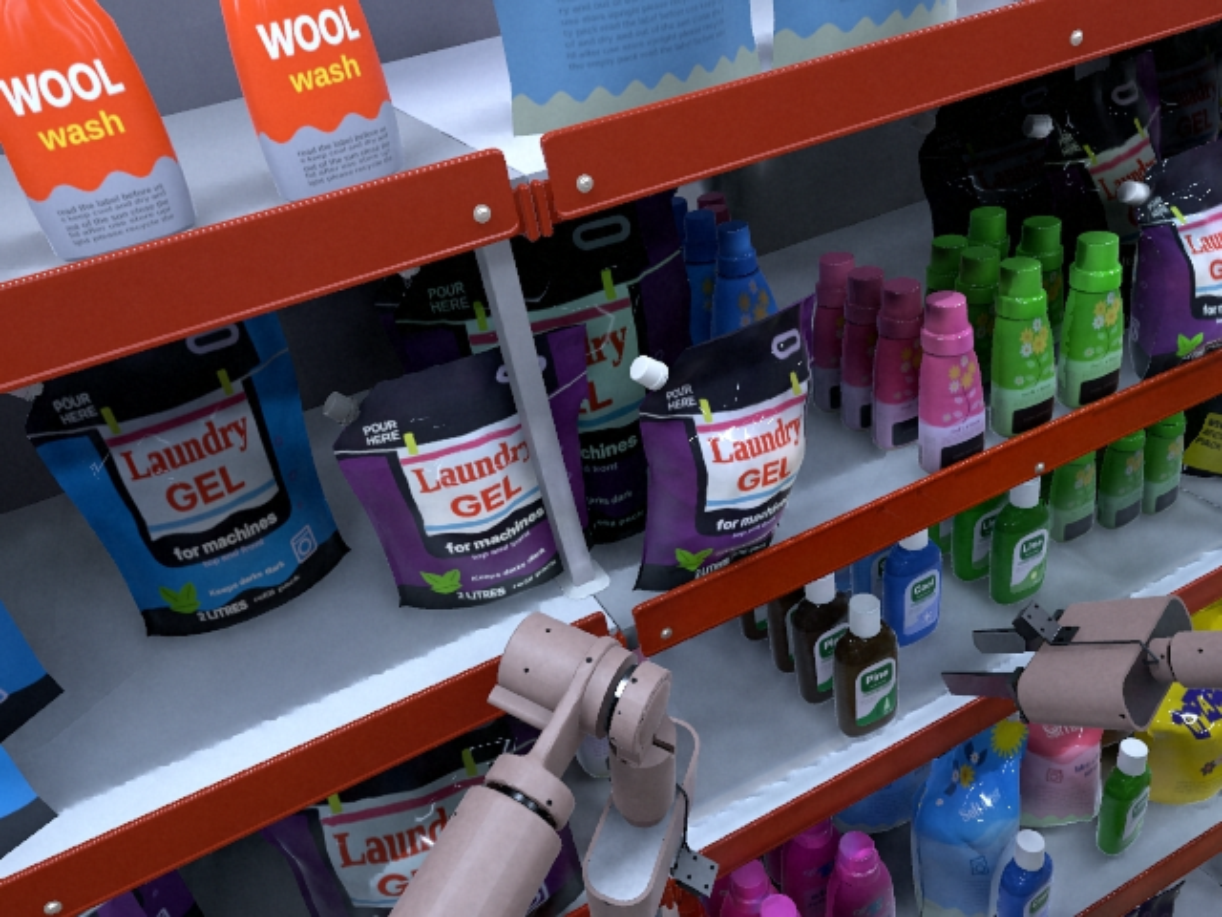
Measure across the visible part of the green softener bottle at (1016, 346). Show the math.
Actual span ≈ 5.4 cm
Endpoints: (993, 346), (1053, 348)
Span in pixels = √((1053 - 993)² + (348 - 346)²) = 60 px
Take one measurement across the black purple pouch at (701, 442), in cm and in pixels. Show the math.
Actual span ≈ 12.9 cm
Endpoints: (641, 443), (807, 441)
Span in pixels = √((807 - 641)² + (443 - 441)²) = 166 px
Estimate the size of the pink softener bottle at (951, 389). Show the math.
Actual span ≈ 15.5 cm
Endpoints: (950, 465), (954, 292)
Span in pixels = √((954 - 950)² + (465 - 292)²) = 173 px
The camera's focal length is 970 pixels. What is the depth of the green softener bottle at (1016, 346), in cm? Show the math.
Depth = focal length · actual span / span in pixels = 970 · 5.4 / 60 = 87.3 cm
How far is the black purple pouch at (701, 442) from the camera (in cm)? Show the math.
Depth = focal length · actual span / span in pixels = 970 · 12.9 / 166 = 75.4 cm
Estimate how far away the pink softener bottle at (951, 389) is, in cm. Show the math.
Depth = focal length · actual span / span in pixels = 970 · 15.5 / 173 = 86.9 cm
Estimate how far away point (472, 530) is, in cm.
77.0
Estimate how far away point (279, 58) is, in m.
0.56
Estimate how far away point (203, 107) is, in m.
1.02
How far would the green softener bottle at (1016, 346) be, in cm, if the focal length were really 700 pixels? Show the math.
Depth = focal length · actual span / span in pixels = 700 · 5.4 / 60 = 63.0 cm
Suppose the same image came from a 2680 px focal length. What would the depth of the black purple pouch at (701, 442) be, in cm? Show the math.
Depth = focal length · actual span / span in pixels = 2680 · 12.9 / 166 = 208.3 cm
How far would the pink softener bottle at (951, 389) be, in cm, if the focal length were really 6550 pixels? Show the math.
Depth = focal length · actual span / span in pixels = 6550 · 15.5 / 173 = 586.8 cm
